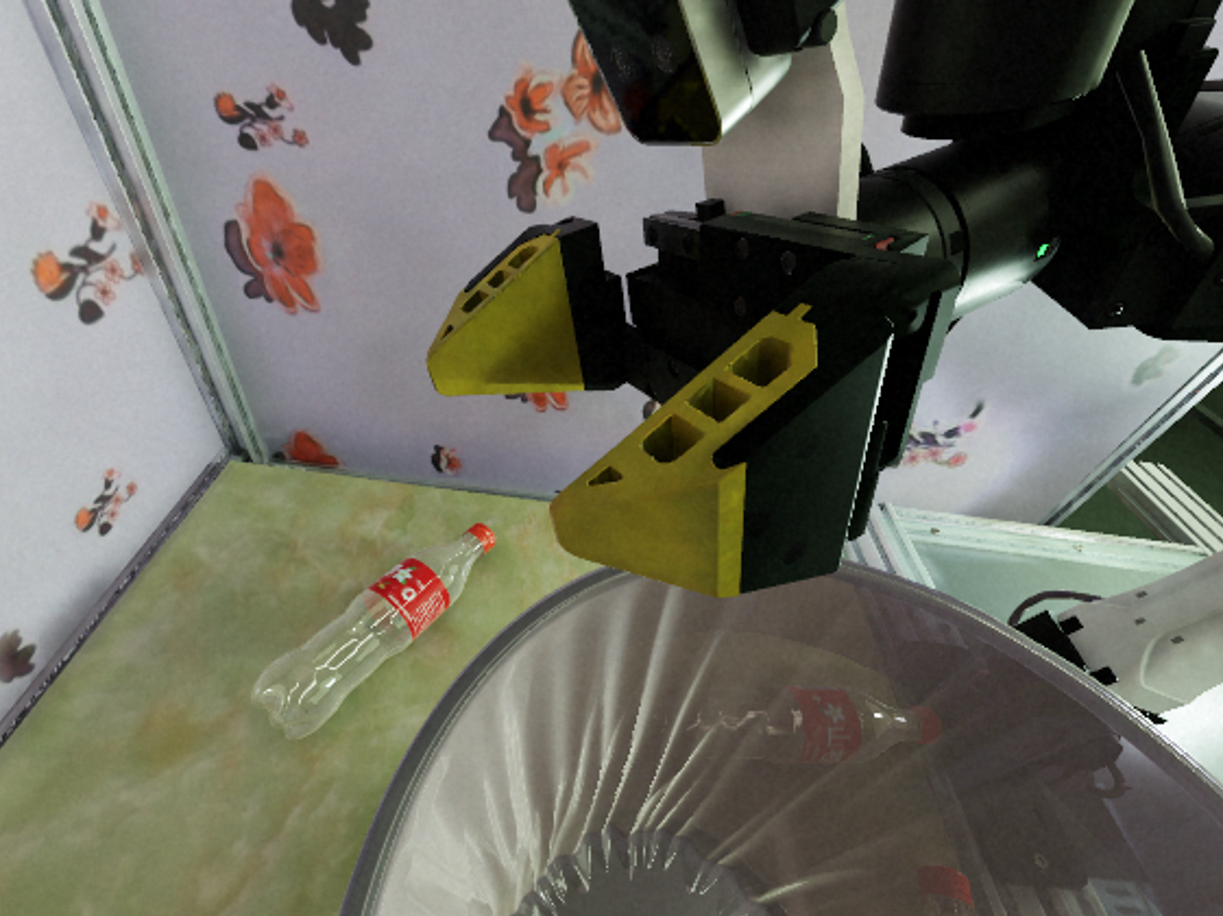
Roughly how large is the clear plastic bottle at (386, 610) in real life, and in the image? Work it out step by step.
True span ≈ 22.8 cm
Opposite edges: (270, 718), (474, 530)
Span in pixels = √((474 - 270)² + (718 - 530)²) = 277 px
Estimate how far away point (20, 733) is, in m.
0.392
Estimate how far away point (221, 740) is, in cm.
40.4
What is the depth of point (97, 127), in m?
0.414
